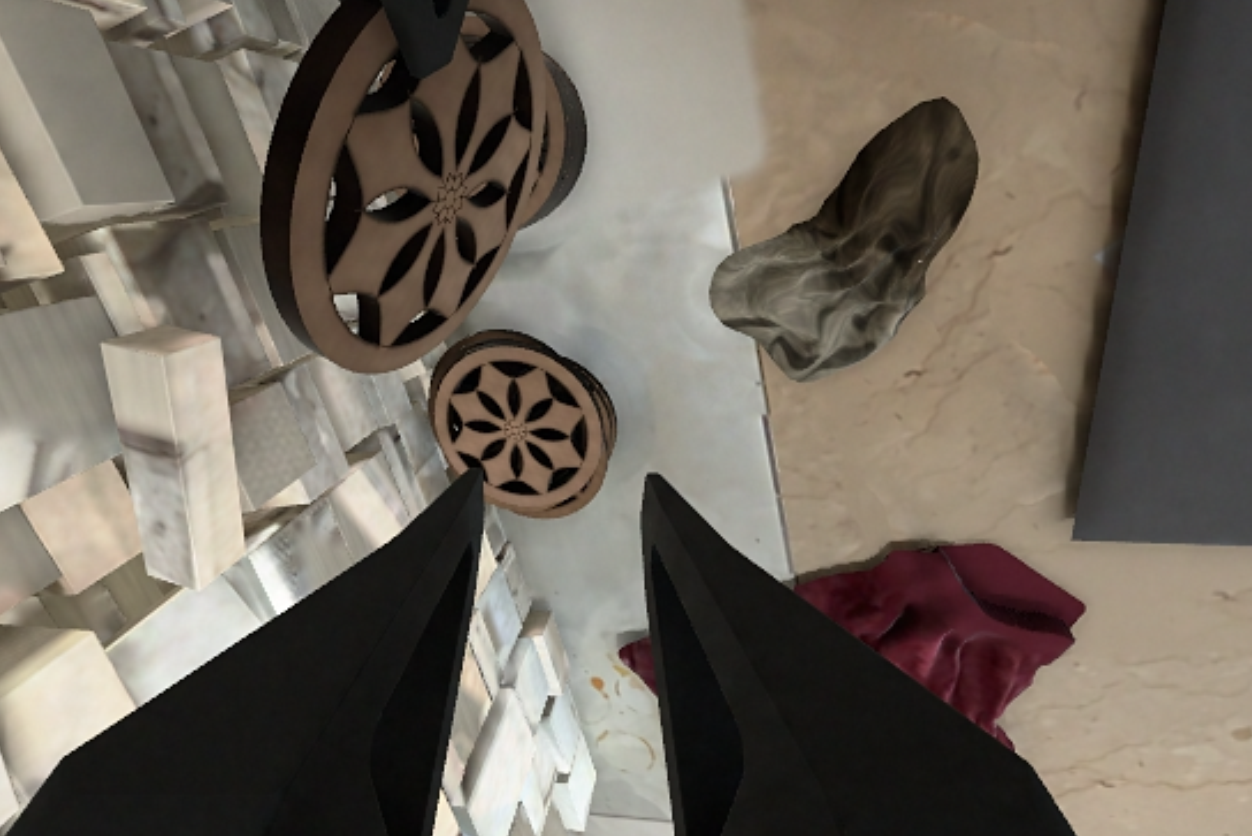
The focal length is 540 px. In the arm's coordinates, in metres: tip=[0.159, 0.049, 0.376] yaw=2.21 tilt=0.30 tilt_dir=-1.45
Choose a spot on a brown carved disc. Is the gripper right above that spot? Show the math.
Brown carved disc: pixel (350, 139)
Going straight down, the gripper lands at: (677, 257)
Offset right in the picture ≈ -0.066 m
Offset up in the picture ≈ 0.071 m
Picture right, in the arm's axes = (cos(yaw), sin(yaw)) = (cos(2.21), sin(2.21)) = (-0.597, 0.803)
Picture up, in the arm's axes = (-sin(yaw), cos(yaw)) = (-0.803, -0.597)
Move = offset right × picture right + offset up × picture up = -0.066 × (-0.597, 0.803) + 0.071 × (-0.803, -0.597) = (-0.018, -0.095) m
New position = tip + move = (0.159, 0.049) + (-0.018, -0.095) = (0.141, -0.046) m
Length of the move = √((-0.018)² + (-0.095)²) = 0.097 m
Lined up (within 0.02 m)? 0.097 ≥ 0.02, so no
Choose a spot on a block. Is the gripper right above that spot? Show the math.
Block: pixel (136, 26)
Going straight down, the gripper lands at: (677, 257)
Offset right in the picture ≈ -0.266 m
Offset up in the picture ≈ 0.120 m
Picture right, in the arm's axes = (cos(yaw), sin(yaw)) = (cos(2.21), sin(2.21)) = (-0.597, 0.803)
Picture up, in the arm's axes = (-sin(yaw), cos(yaw)) = (-0.803, -0.597)
Move = offset right × picture right + offset up × picture up = -0.266 × (-0.597, 0.803) + 0.120 × (-0.803, -0.597) = (0.062, -0.285) m
New position = tip + move = (0.159, 0.049) + (0.062, -0.285) = (0.221, -0.236) m
Length of the move = √(0.062² + (-0.285)²) = 0.292 m
Lined up (within 0.02 m)? 0.292 ≥ 0.02, so no
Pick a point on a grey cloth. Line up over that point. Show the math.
Grey cloth: pixel (912, 196)
Going straight down, the gripper lands at: (677, 257)
Offset right in the picture ≈ 0.153 m
Offset up in the picture ≈ 0.055 m
Picture right, in the arm's axes = (cos(yaw), sin(yaw)) = (cos(2.21), sin(2.21)) = (-0.597, 0.803)
Picture up, in the arm's axes = (-sin(yaw), cos(yaw)) = (-0.803, -0.597)
Move = offset right × picture right + offset up × picture up = 0.153 × (-0.597, 0.803) + 0.055 × (-0.803, -0.597) = (-0.136, 0.090) m
New position = tip + move = (0.159, 0.049) + (-0.136, 0.090) = (0.023, 0.139) m
Length of the move = √((-0.136)² + 0.090²) = 0.163 m
Lined up before the move (within 0.02 m)? 0.163 ≥ 0.02, so no
